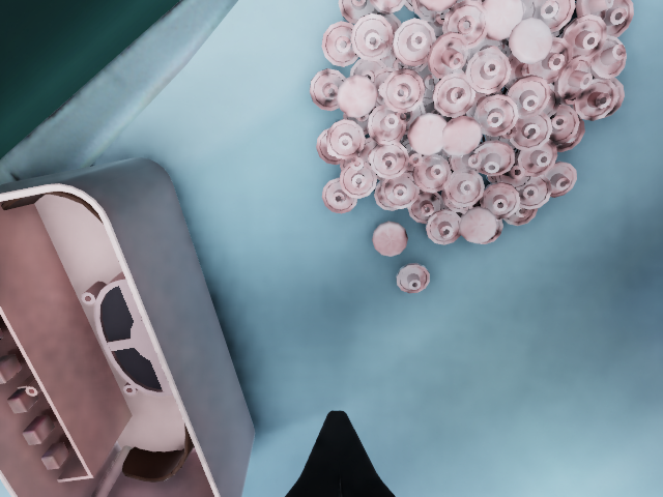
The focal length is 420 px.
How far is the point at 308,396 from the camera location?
23.0cm

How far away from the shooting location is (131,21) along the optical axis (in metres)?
0.19

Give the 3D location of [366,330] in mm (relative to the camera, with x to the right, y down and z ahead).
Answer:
(18, 42, 214)

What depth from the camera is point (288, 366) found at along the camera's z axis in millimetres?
223

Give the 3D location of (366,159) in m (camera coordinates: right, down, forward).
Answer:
(0.015, -0.037, 0.176)

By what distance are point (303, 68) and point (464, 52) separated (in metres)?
0.06

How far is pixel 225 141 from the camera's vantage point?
181 millimetres

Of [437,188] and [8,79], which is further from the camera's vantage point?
[8,79]

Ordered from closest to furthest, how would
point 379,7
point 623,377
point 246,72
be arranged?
1. point 379,7
2. point 246,72
3. point 623,377

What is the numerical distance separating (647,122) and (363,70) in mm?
121

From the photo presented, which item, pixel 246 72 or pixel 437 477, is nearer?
pixel 246 72

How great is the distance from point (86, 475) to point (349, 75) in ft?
0.71

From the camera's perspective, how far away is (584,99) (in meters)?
0.16

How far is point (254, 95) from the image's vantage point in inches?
6.84

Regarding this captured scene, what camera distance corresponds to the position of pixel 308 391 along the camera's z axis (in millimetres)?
229

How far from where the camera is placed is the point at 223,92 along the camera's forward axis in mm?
173

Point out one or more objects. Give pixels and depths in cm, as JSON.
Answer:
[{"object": "pink disc", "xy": [419, 282], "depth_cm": 19.4}, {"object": "brown strap", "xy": [136, 458], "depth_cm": 23.6}]

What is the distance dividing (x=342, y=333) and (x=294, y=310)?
0.03m
